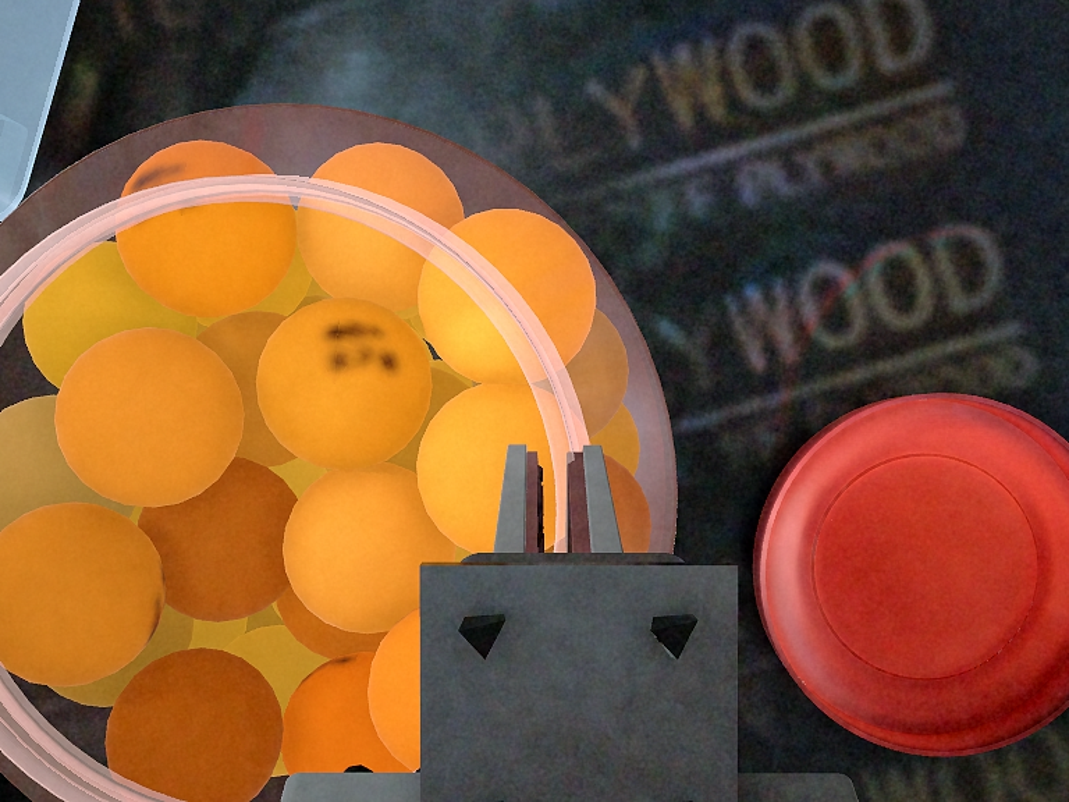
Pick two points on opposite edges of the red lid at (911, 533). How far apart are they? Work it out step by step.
Actual size ≈ 12.7 cm
Edge pixels: (911, 395), (911, 753)
Size in pixels = 753 - 395 = 358 px
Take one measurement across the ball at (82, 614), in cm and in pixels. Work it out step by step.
Actual size ≈ 3.9 cm
Edge pixels: (82, 502), (82, 684)
Size in pixels = 684 - 502 = 182 px
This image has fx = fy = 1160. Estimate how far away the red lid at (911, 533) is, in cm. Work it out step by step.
Depth = focal length * actual size / size in pixels = 1160 * 12.7 / 358 = 41.2 cm
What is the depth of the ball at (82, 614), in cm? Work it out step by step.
Depth = focal length * actual size / size in pixels = 1160 * 3.9 / 182 = 24.9 cm
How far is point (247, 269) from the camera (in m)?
0.25
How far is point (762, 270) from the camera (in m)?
0.43
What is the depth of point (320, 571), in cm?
25.4
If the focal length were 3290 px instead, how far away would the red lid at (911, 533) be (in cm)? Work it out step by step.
Depth = focal length * actual size / size in pixels = 3290 * 12.7 / 358 = 116.7 cm
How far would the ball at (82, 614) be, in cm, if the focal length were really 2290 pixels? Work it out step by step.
Depth = focal length * actual size / size in pixels = 2290 * 3.9 / 182 = 49.1 cm
